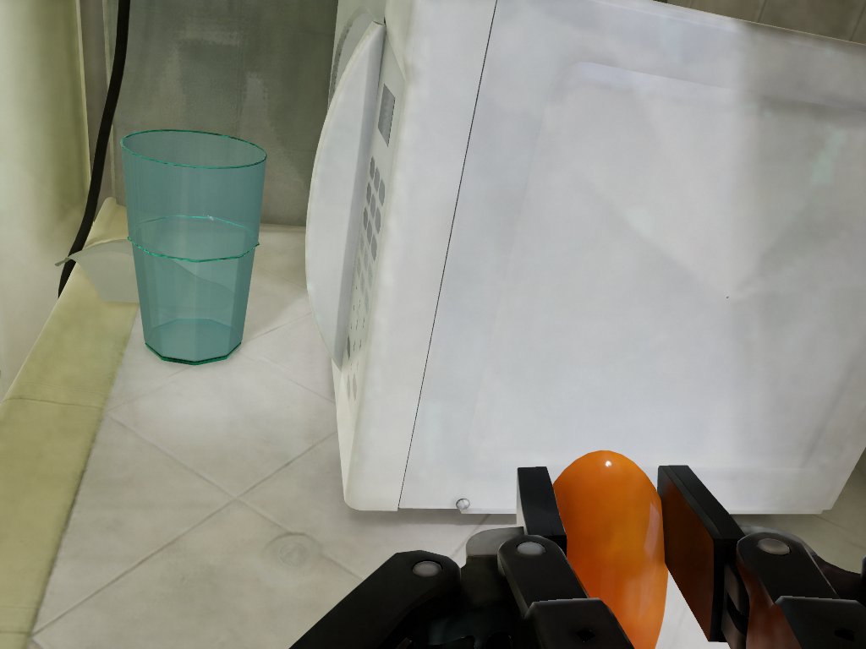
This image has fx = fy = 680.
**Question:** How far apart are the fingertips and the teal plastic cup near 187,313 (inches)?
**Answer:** The fingertips are 13.5 in from the teal plastic cup near 187,313.

